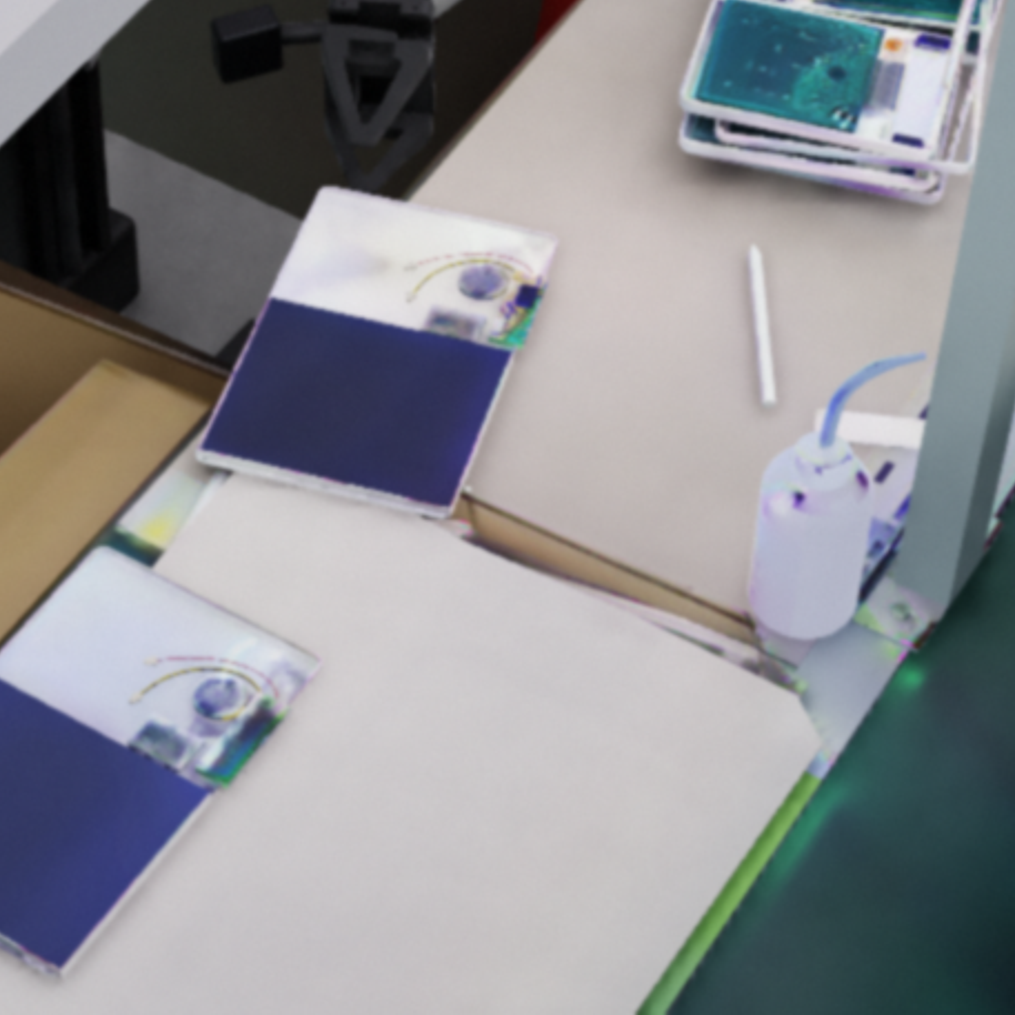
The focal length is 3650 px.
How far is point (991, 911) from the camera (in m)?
1.865
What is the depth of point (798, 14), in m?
2.255
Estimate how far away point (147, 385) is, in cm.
223.7
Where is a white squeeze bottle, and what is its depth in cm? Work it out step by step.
Pixel: (809, 576)
Edges: (755, 536), (865, 553)
Apparent size = √((865 − 755)² + (553 − 536)²) = 111 px
Actual size ≈ 5.9 cm
Distance = focal length × actual size / apparent size = 3650 × 5.9 / 111 = 194.0 cm
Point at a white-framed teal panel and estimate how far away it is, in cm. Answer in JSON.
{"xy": [829, 69], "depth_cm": 221.9}
